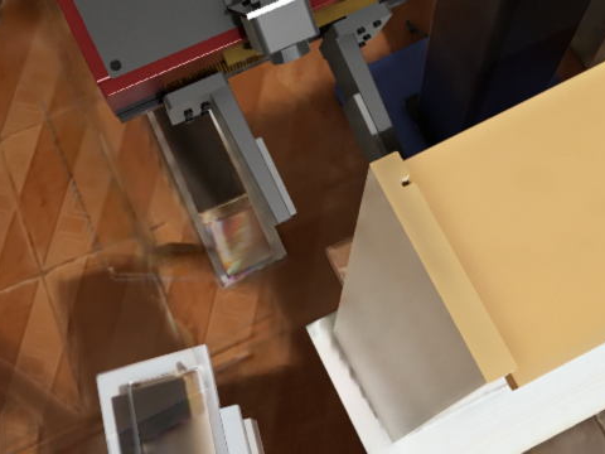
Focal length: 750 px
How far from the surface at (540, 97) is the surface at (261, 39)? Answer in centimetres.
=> 11.0
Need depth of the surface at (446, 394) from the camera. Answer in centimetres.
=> 31.9
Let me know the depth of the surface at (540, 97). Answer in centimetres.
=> 28.7
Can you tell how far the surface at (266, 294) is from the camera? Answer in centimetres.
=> 143.9
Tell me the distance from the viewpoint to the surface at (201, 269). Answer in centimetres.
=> 146.4
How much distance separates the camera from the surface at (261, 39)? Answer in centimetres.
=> 28.5
